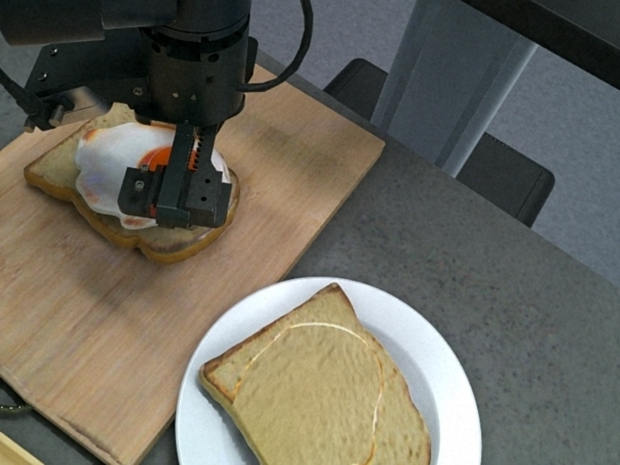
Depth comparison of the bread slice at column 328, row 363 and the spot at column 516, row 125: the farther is the spot at column 516, row 125.
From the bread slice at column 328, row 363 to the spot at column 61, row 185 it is 229 mm.
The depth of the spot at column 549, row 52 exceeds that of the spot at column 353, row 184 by 1412 mm.
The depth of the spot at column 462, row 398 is 427 mm.
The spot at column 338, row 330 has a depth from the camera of 418 mm.
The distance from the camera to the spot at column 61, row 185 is 443 mm.
